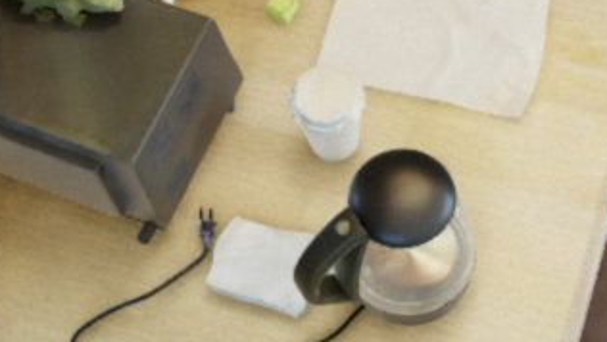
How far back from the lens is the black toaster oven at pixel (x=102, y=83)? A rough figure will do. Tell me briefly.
It's about 1.6 m away.

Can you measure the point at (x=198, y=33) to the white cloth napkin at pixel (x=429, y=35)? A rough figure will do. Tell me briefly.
Roughly 0.3 m in a straight line.

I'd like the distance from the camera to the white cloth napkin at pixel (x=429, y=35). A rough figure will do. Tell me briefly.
Approximately 1.8 m.

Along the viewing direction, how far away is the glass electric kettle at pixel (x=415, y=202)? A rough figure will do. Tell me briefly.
That's 1.5 m.

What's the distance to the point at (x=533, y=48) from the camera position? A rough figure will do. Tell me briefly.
Maybe 1.8 m.

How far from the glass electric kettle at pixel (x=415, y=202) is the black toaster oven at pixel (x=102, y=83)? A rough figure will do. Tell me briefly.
They're about 0.4 m apart.

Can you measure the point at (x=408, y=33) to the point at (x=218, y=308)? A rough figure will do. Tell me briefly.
They're about 0.4 m apart.

